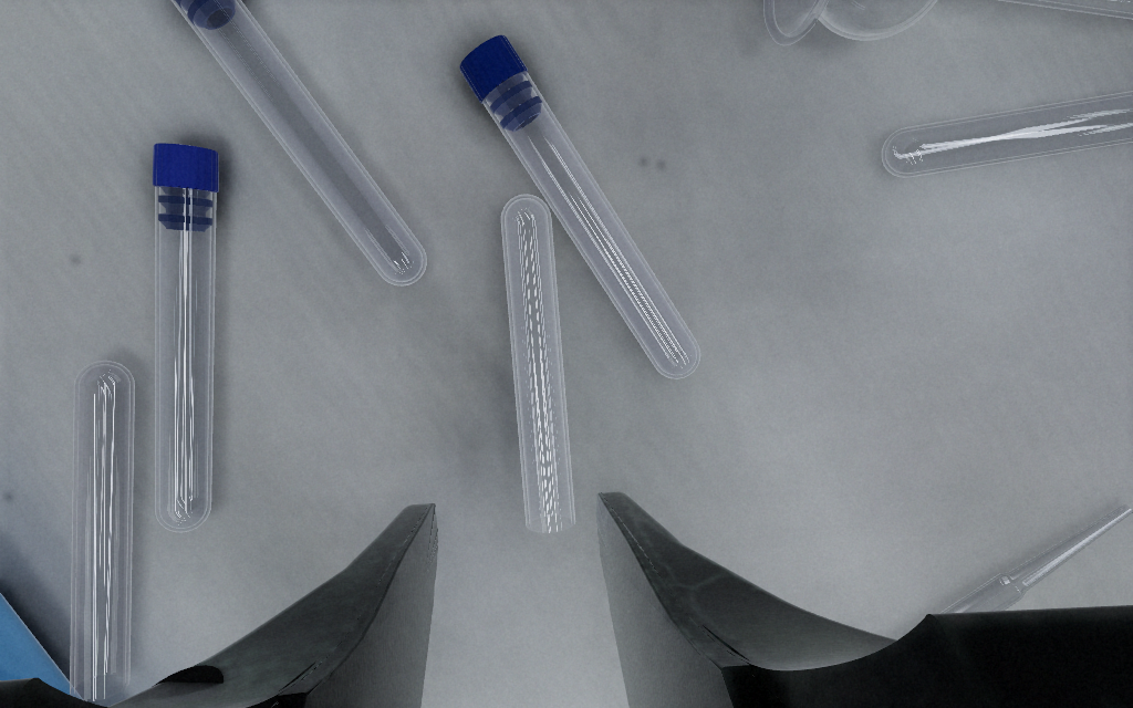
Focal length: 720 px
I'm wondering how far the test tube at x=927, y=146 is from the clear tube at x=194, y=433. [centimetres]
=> 17.8 centimetres
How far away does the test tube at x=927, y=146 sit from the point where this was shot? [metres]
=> 0.163 metres
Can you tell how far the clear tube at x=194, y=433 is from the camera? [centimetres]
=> 16.0 centimetres
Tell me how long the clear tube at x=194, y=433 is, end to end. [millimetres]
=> 76 millimetres
